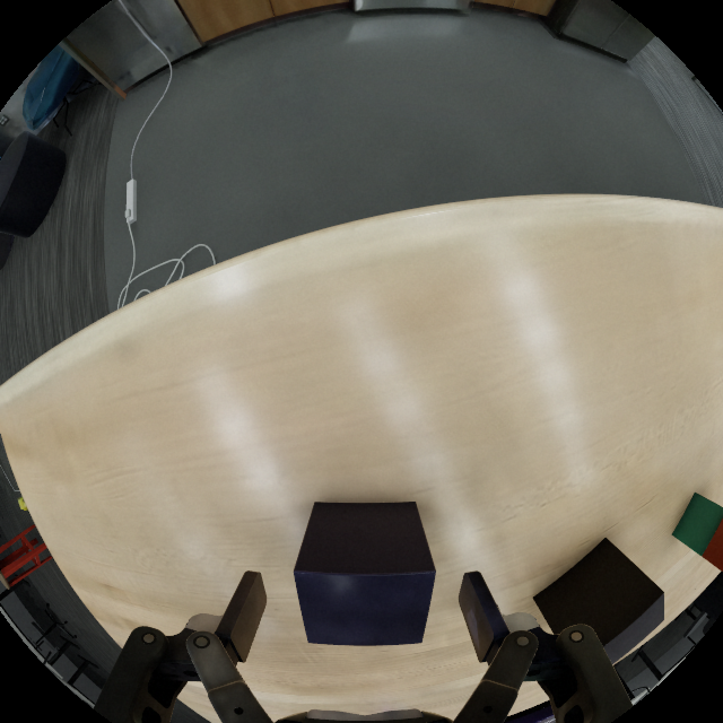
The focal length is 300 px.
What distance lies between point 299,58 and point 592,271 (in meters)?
1.862

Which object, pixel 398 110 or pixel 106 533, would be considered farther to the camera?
pixel 398 110

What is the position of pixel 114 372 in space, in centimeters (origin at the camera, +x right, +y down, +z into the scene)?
(-13.9, 0.6, 13.1)

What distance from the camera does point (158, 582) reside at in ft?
0.475

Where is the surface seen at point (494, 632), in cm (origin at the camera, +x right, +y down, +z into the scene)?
(4.4, 8.9, 6.4)

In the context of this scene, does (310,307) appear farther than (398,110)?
No

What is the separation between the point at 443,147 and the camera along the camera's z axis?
1.057 metres

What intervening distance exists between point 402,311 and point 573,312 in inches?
3.49

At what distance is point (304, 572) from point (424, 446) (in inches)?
2.93

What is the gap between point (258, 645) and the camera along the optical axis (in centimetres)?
14.8

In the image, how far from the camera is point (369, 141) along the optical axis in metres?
1.060

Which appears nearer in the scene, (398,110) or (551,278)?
(551,278)

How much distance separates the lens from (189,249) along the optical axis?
1.105m

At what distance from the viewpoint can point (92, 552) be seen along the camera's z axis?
0.479ft

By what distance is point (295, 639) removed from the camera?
14.6 cm

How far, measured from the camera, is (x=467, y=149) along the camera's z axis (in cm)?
105.5

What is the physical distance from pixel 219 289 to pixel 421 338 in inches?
3.70
